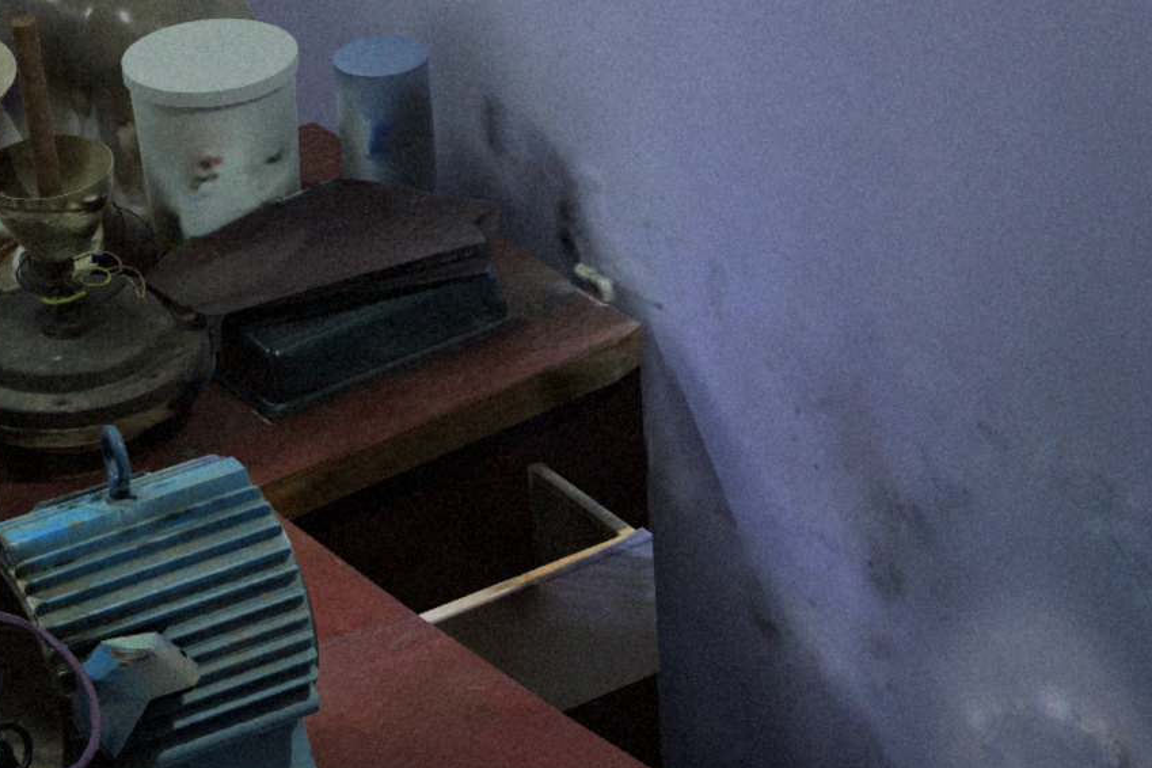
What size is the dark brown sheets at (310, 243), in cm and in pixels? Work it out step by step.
Real size ≈ 30.7 cm
Edges: (145, 274), (500, 208)
Size in pixels = √((500 − 145)² + (274 − 208)²) = 361 px
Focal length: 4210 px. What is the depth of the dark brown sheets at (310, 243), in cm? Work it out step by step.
Depth = focal length × real size / size in pixels = 4210 × 30.7 / 361 = 358.0 cm
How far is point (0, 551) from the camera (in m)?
2.81
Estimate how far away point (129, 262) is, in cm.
362.7
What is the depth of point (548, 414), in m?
3.49
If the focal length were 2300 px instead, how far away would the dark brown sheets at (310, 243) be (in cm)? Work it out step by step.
Depth = focal length × real size / size in pixels = 2300 × 30.7 / 361 = 195.6 cm
